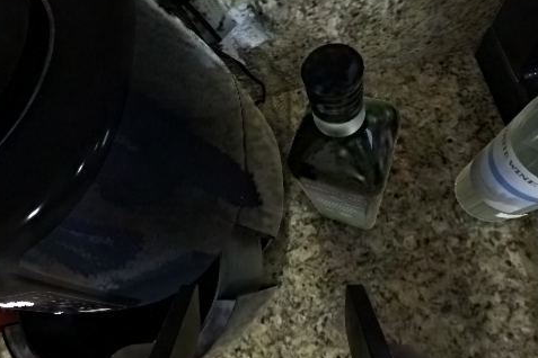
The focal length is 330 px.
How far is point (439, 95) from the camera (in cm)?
46.0
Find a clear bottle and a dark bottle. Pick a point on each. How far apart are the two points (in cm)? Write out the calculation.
Clear bottle: at (536, 170), depth ≈ 23.7 cm
Dark bottle: at (338, 153), depth ≈ 21.5 cm
Difference in the image plane ≈ 14.6 cm
Depth difference = 23.7 − 21.5 = 2.2 cm
Straight-line distance = √(difference in the image plane² + depth difference²) = √(14.6² + 2.2²) = 14.8 cm
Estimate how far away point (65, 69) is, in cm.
17.7
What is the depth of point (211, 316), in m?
0.271
